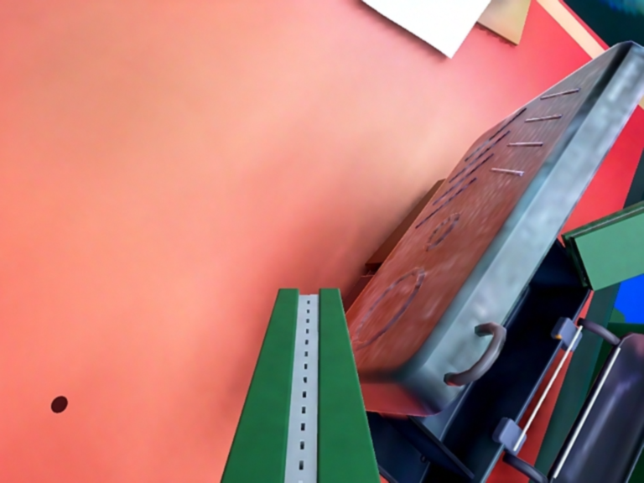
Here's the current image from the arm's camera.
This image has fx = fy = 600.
The spot at x=614, y=38 has a depth from the camera of 34.1 cm.
Looking through the camera, the spot at x=231, y=206 is about 22.7 cm away.
The Euclidean distance from the spot at x=257, y=4 to the spot at x=614, y=38 measures 22.0 cm.
